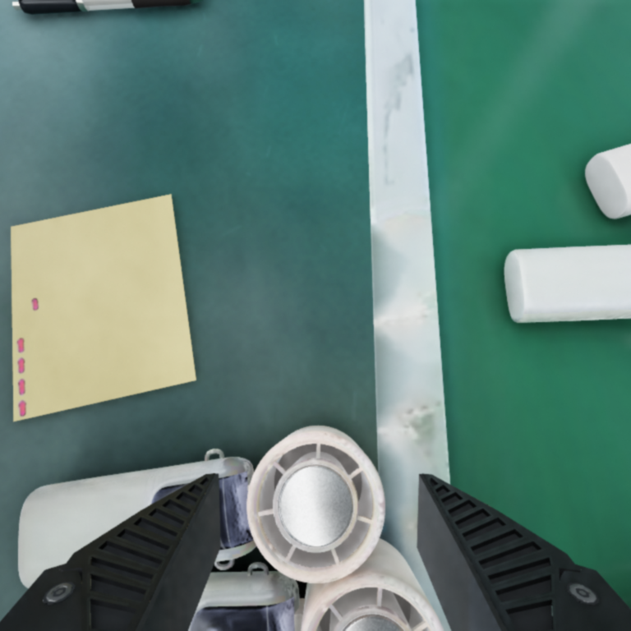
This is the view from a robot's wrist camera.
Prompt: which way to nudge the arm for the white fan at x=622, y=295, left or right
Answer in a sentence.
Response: The side of the gripper that the white fan at x=622, y=295 is on is the right.

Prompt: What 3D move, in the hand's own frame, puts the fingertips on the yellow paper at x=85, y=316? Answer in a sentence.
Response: For the tool tip to get to the yellow paper, move it 14 centimeters left, 6 centimeters up and 9 centimeters forward.

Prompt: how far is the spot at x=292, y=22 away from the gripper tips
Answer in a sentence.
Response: The spot at x=292, y=22 sits 32 centimeters from the gripper's fingertips.

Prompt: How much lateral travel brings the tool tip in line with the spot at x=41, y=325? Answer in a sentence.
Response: To line the gripper up with the spot at x=41, y=325, it needs to move 16 centimeters left.

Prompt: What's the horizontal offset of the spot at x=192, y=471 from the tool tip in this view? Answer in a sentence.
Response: Measured sideways from the fingers, the position of the spot at x=192, y=471 is 6 centimeters left.

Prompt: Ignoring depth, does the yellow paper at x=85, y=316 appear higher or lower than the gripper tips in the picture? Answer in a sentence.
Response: In the picture, the yellow paper at x=85, y=316 appears higher than the gripper tips.

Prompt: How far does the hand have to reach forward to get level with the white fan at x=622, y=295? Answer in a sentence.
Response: The approach-axis offset between the TCP and the white fan at x=622, y=295 is 7 centimeters.

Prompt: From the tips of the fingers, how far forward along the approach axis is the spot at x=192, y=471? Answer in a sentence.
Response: The approach-axis offset between the TCP and the spot at x=192, y=471 is 3 centimeters.

